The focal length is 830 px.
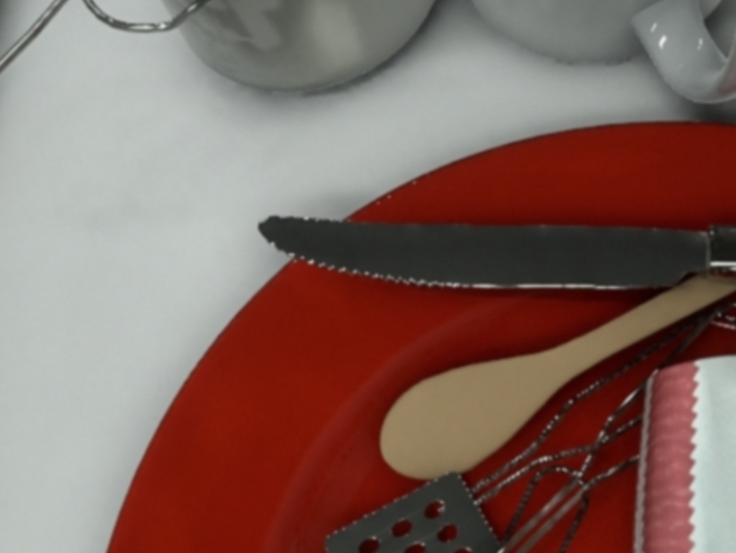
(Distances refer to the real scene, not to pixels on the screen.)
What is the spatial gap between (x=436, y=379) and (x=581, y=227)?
5.1cm

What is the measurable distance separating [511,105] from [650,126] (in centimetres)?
4.8

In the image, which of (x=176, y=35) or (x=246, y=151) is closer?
(x=246, y=151)

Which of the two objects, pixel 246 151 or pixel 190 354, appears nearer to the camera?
pixel 190 354

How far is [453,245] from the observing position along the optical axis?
0.205 meters

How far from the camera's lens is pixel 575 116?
24.1 centimetres

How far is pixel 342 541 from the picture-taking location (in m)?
0.198

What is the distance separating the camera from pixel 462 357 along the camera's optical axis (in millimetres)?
214

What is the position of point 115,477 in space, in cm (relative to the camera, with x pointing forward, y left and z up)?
(22.5, 6.9, -5.5)

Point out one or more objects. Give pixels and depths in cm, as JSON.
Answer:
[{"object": "wooden spoon", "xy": [447, 412], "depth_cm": 20.5}, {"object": "knife", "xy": [555, 257], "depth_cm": 19.9}, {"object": "steel turner", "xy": [456, 495], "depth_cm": 20.0}]

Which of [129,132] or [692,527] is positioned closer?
[692,527]

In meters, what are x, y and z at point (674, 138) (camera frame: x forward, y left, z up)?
(0.208, -0.076, 0.034)

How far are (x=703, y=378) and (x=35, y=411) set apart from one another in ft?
0.583

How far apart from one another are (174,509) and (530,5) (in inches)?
6.36

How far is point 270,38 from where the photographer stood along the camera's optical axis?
0.763 feet

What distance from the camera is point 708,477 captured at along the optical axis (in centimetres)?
16.1

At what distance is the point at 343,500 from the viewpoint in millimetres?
207

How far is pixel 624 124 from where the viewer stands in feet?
0.691
